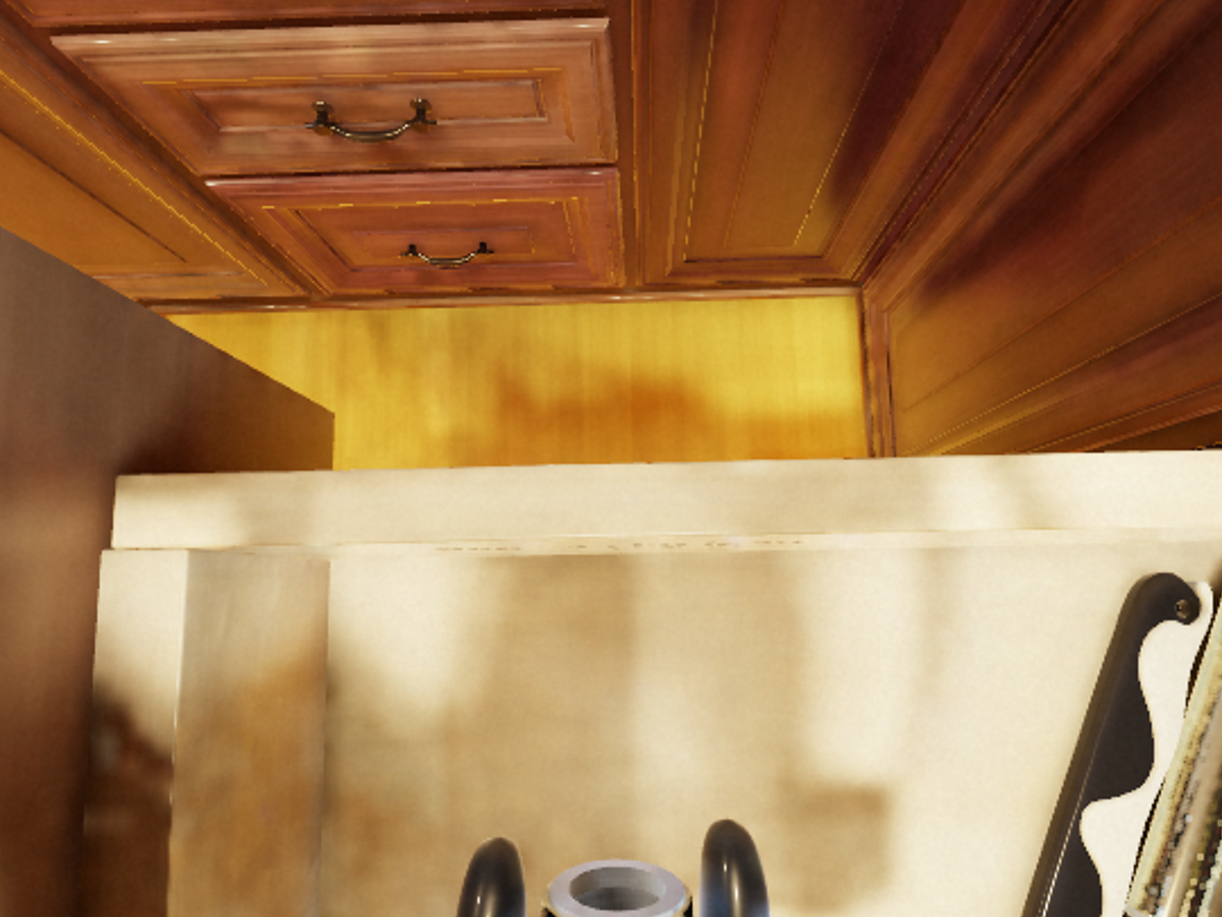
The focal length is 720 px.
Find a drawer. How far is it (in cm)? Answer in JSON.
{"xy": [218, 89], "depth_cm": 53.5}
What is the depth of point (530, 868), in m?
0.201
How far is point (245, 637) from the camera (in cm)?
16.7
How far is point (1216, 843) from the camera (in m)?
0.185
